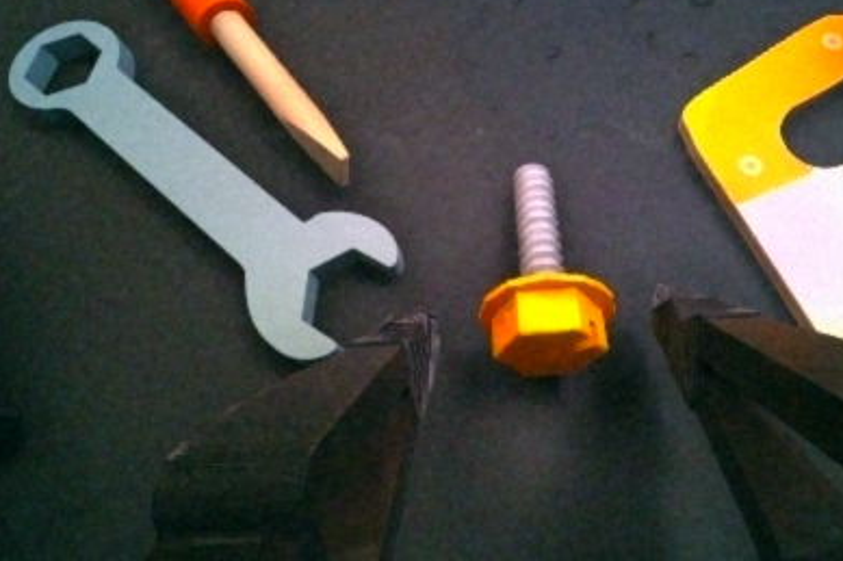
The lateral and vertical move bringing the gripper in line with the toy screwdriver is 10 centimetres to the left and 6 centimetres up.
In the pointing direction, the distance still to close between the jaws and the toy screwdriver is 8 centimetres.
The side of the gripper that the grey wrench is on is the left.
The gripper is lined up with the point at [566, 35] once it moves 1 centimetre to the right and 5 centimetres up.
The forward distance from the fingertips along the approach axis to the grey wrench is 4 centimetres.
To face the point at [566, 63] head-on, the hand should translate 1 centimetre to the right and 5 centimetres up.
